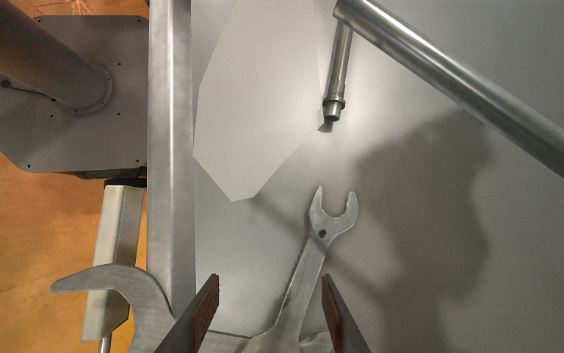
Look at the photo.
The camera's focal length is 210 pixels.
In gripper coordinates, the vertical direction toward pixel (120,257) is down.
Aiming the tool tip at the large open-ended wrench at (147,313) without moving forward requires 14 centimetres to the left and 6 centimetres down.
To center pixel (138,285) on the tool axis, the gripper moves 15 centimetres to the left and 3 centimetres down.
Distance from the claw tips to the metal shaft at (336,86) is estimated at 24 centimetres.
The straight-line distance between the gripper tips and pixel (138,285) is 16 centimetres.
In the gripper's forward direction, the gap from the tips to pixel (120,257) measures 19 centimetres.
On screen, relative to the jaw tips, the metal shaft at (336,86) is higher.
